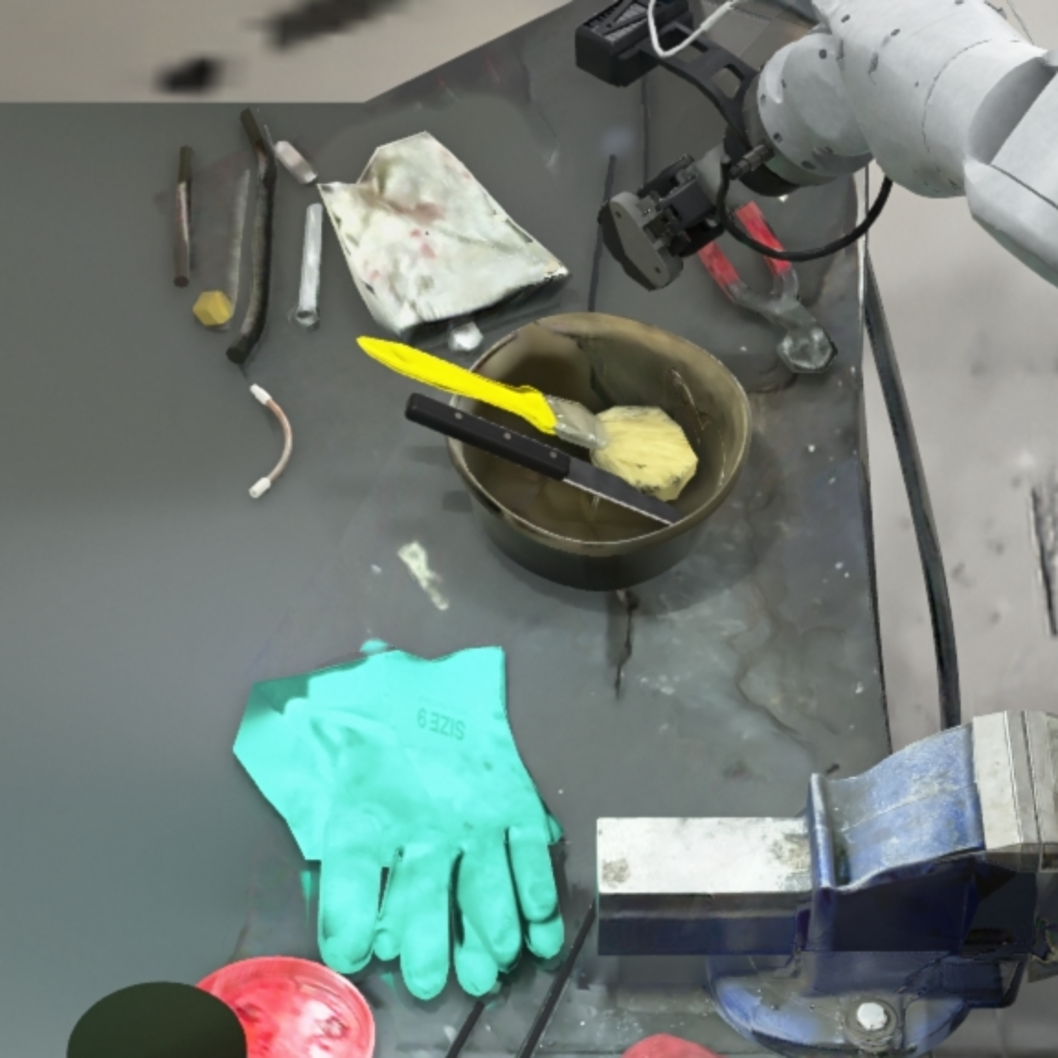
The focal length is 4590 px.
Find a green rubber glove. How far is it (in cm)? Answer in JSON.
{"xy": [449, 831], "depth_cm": 253.4}
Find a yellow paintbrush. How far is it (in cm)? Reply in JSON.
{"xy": [640, 452], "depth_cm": 273.1}
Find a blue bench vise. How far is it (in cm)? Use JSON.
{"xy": [919, 825], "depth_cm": 239.3}
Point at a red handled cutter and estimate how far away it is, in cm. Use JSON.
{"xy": [812, 346], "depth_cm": 283.6}
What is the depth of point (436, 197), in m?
2.89
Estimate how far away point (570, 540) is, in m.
2.64
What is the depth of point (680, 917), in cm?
242.3
